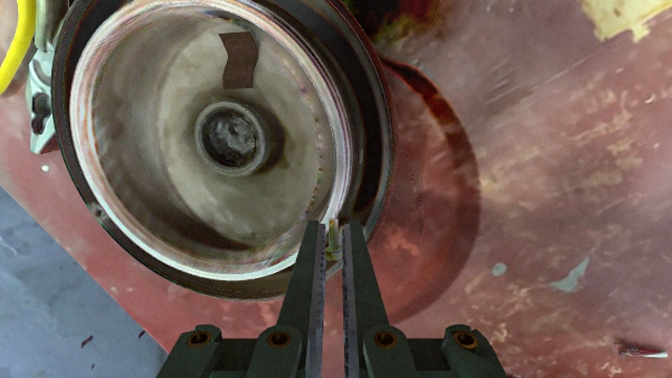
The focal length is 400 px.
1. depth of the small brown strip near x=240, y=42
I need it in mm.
around 208mm
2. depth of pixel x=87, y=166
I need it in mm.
around 213mm
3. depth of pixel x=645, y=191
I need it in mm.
around 203mm
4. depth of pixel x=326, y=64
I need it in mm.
around 183mm
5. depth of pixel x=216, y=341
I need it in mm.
around 100mm
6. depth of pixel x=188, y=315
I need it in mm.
around 297mm
